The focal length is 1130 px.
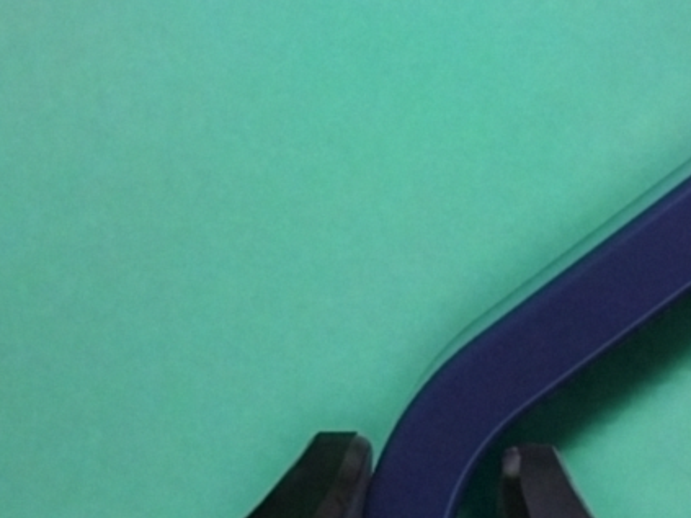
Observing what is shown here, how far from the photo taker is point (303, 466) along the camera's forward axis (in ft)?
0.36

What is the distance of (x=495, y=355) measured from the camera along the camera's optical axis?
0.351 feet

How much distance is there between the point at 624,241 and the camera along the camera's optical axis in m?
0.10

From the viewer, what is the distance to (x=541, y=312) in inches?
4.18

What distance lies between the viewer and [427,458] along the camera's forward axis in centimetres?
10.8

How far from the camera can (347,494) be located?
0.10 metres

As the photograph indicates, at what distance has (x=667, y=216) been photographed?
0.341ft

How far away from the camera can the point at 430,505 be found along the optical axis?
0.11 meters

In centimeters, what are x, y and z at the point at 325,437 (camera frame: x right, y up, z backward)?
(-0.2, -1.8, -11.7)

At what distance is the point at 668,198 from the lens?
10.4 centimetres

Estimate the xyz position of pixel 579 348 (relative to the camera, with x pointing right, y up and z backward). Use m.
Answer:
(0.022, -0.009, -0.106)
